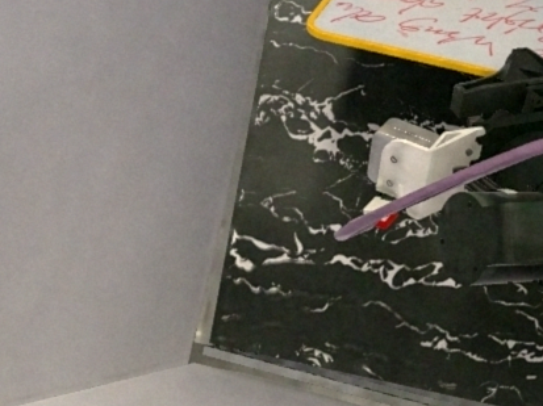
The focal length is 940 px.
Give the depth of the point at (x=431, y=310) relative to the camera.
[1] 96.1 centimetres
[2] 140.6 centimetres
[1] 96.1 centimetres
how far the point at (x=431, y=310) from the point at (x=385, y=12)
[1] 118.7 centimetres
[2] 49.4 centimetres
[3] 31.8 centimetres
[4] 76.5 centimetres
[3] 31.8 centimetres
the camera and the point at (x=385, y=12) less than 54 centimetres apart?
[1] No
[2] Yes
[1] No
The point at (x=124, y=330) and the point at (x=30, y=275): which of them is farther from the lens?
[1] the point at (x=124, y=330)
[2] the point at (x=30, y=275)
[1] the point at (x=124, y=330)
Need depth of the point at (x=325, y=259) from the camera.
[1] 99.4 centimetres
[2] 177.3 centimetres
[1] 99.4 centimetres
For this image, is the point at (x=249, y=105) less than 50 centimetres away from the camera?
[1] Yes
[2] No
[2] No
